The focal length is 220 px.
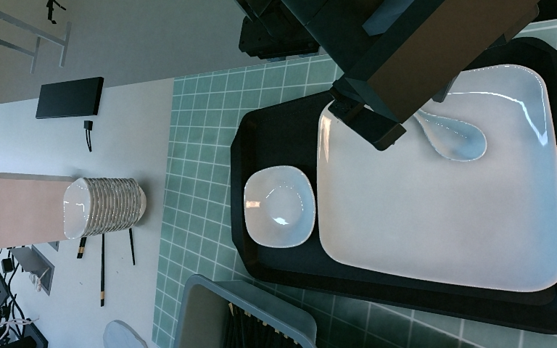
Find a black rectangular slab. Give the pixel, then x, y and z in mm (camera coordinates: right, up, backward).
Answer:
[84, 98], at (-704, 272, -782)

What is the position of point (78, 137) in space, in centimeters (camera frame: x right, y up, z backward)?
(-75.1, 13.8, -81.0)

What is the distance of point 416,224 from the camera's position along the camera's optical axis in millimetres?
267

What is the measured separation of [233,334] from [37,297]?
103.6cm

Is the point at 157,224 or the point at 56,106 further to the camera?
the point at 56,106

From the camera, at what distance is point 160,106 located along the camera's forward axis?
575 mm

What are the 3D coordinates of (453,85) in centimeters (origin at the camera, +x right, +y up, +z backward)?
(20.8, 10.5, -25.6)

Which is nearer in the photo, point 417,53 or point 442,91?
point 417,53

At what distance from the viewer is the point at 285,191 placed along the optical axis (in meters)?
0.364

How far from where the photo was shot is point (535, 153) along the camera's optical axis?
0.719ft

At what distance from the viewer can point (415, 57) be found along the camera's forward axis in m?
0.079

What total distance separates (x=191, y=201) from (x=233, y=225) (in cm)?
15.9

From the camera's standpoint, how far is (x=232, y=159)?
39.3 centimetres

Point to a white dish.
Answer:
(279, 196)

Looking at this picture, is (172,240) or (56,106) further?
(56,106)

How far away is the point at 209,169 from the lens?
46.5 centimetres

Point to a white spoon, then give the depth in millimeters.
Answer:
[447,136], 257 millimeters

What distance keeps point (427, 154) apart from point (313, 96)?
18.2cm

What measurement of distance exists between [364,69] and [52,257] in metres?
1.219

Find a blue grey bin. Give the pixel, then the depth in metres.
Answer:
(200, 308), 0.356 metres

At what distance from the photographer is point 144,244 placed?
55.3cm
